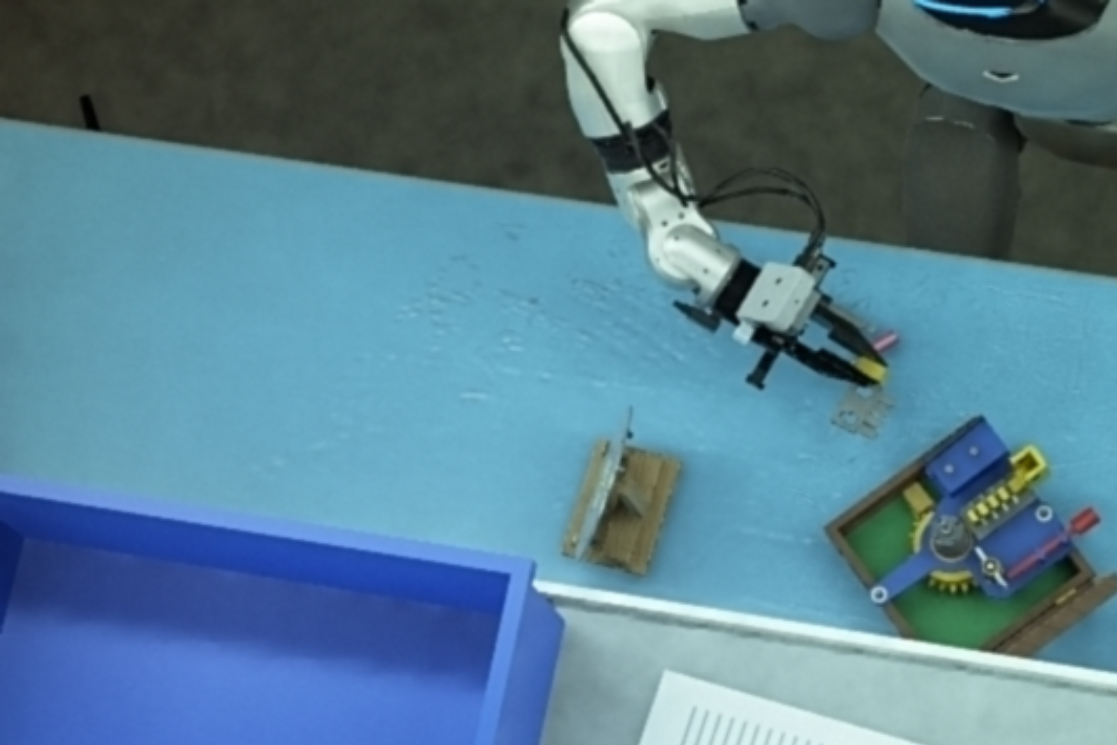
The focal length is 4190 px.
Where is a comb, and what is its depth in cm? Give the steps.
Location: (872, 403)
Opposite edges: (852, 432), (883, 367)
Size in pixels = √((883 - 852)² + (432 - 367)²) = 72 px
True size ≈ 5.7 cm
Depth = focal length × true size / size in pixels = 4190 × 5.7 / 72 = 331.7 cm
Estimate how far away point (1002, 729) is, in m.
2.82
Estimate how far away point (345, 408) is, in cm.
344.5
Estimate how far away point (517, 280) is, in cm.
344.8
